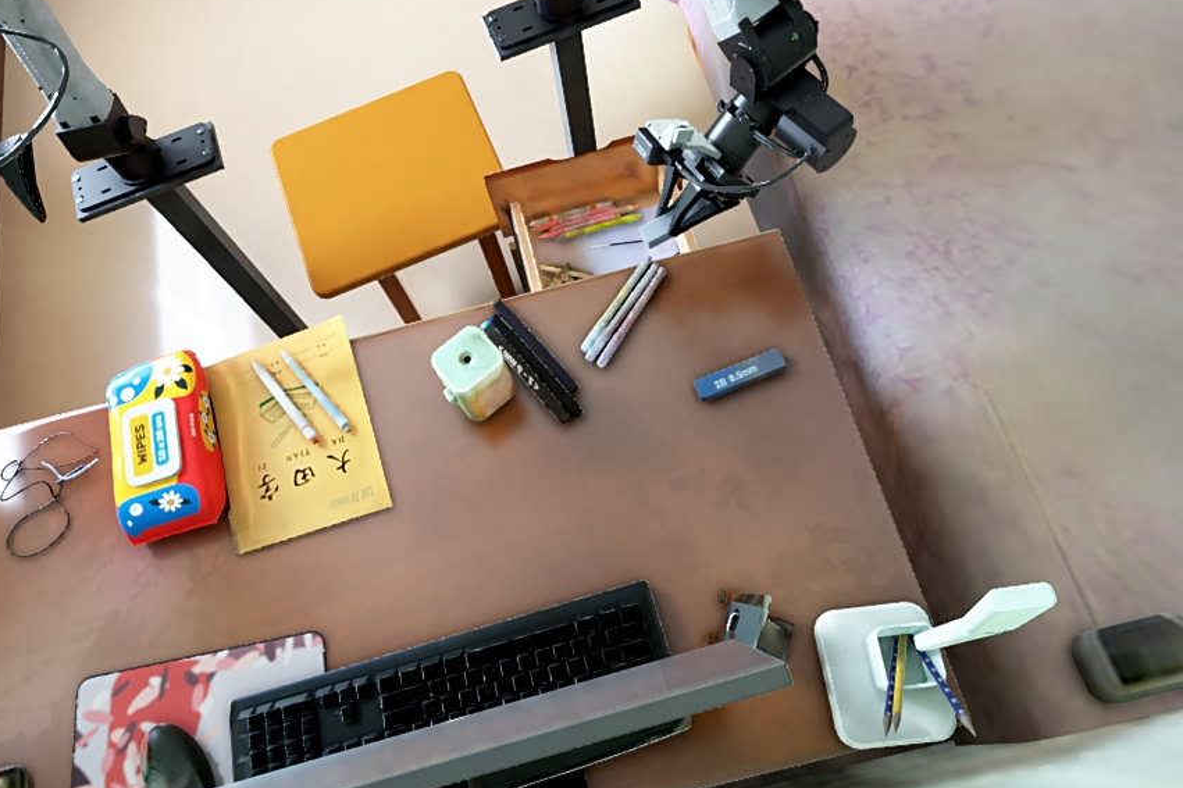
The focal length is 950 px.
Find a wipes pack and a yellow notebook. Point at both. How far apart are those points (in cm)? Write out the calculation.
Wipes pack: pixel (154, 406), depth ≈ 110.9 cm
Yellow notebook: pixel (282, 474), depth ≈ 111.1 cm
Offset in the image plane ≈ 16.9 cm
Depth offset = 111.1 - 110.9 = 0.2 cm
Total distance = √(offset in the image plane² + depth offset²) = √(16.9² + 0.2²) = 16.9 cm
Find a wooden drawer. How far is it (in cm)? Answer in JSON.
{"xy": [558, 181], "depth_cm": 141.8}
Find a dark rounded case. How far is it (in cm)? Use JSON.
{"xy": [1175, 653], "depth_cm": 108.9}
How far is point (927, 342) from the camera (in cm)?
134.2
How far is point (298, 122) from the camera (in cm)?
231.2
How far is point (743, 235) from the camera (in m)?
2.000
